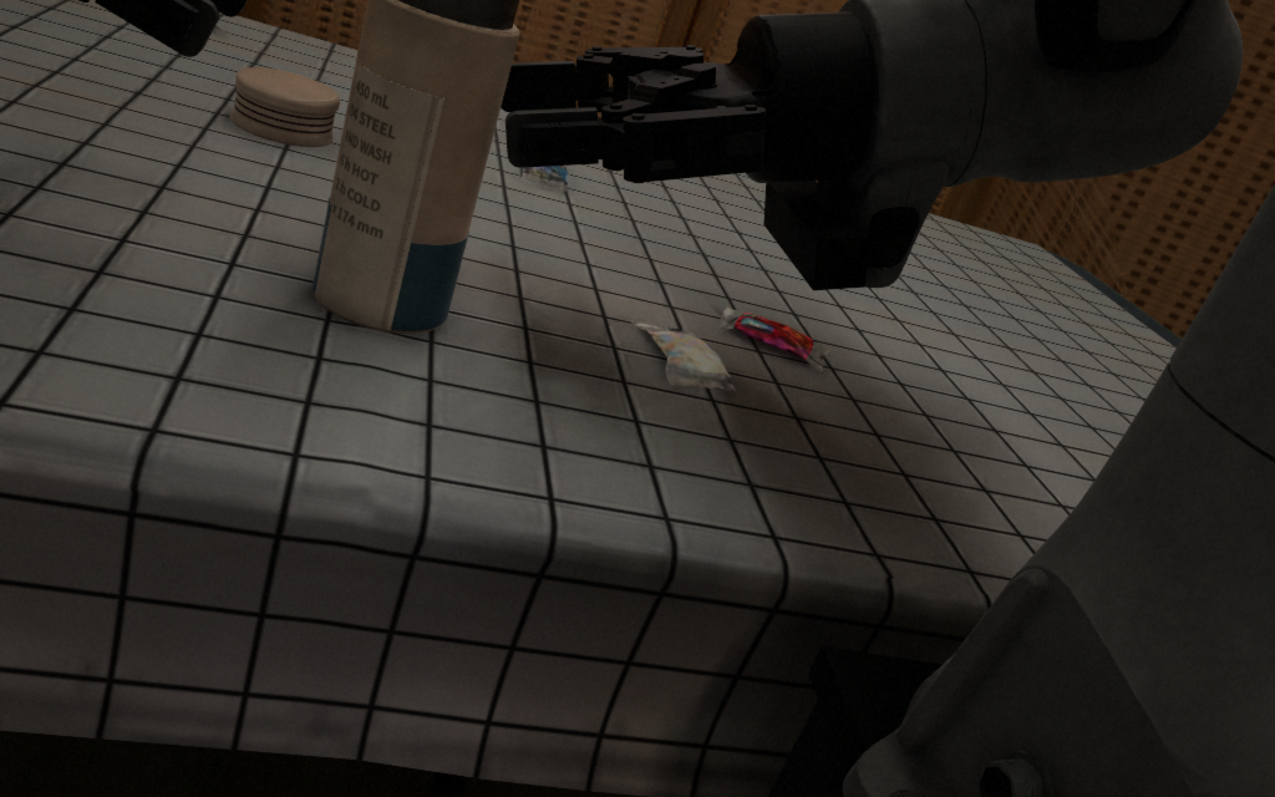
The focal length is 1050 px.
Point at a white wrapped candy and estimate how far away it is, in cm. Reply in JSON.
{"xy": [681, 350], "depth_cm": 55.2}
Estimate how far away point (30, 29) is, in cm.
71.0
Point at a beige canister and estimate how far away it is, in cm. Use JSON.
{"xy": [415, 150], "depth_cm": 44.1}
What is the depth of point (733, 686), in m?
0.43
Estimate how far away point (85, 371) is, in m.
0.38
